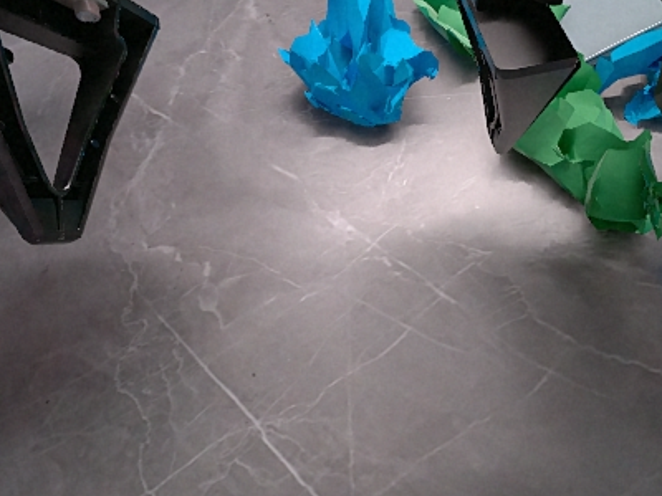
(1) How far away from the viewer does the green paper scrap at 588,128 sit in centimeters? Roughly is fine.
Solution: 17 cm
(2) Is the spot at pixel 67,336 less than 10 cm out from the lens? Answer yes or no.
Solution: No
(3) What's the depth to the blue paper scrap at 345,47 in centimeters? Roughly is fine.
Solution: 24 cm
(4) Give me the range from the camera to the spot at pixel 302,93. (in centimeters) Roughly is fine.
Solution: 25 cm
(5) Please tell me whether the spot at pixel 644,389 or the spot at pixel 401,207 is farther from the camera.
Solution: The spot at pixel 401,207
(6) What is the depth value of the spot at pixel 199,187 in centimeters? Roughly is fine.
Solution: 24 cm
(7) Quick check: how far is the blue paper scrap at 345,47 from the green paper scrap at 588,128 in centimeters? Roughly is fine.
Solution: 14 cm
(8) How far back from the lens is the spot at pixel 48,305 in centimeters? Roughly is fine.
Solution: 24 cm
